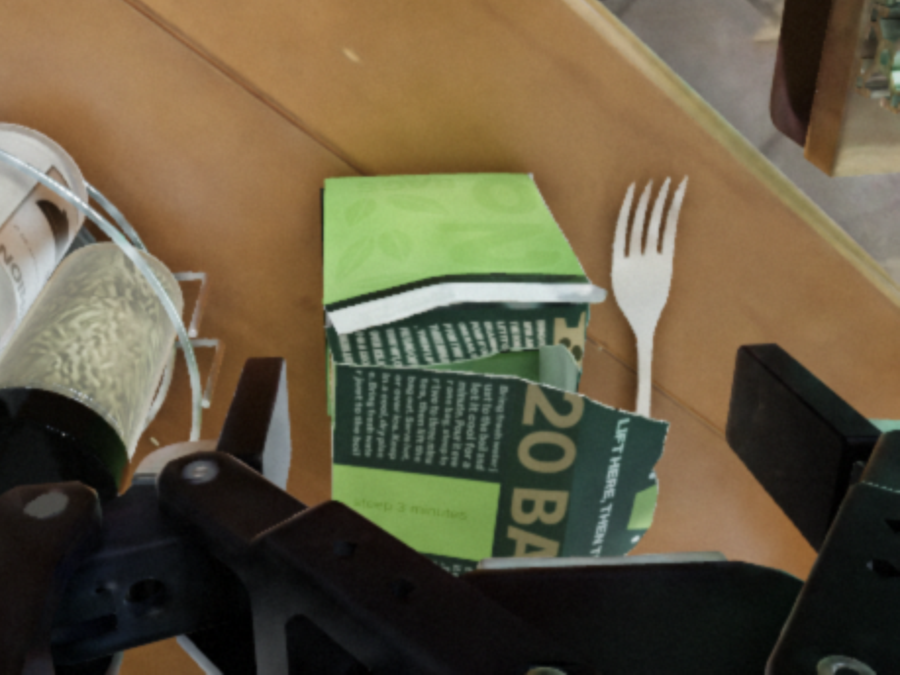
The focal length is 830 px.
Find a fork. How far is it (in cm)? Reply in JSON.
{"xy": [648, 291], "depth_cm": 29.6}
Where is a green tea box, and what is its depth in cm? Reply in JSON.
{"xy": [469, 277], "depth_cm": 19.9}
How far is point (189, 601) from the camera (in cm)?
10.9
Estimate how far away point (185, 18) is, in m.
0.247
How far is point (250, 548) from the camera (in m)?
0.093
